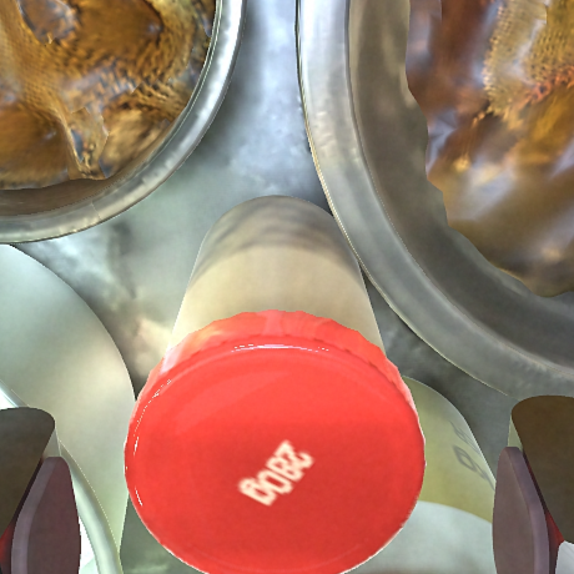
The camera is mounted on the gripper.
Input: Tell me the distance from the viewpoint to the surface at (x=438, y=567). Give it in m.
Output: 0.178 m
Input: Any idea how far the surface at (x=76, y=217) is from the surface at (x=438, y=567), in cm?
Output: 13.1 cm
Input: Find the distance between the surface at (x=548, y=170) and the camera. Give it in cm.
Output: 24.4 cm
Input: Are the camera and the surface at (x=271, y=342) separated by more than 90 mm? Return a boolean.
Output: True
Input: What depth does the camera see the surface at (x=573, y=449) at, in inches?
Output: 5.1 in
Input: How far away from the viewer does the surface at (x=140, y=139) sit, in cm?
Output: 21.3 cm
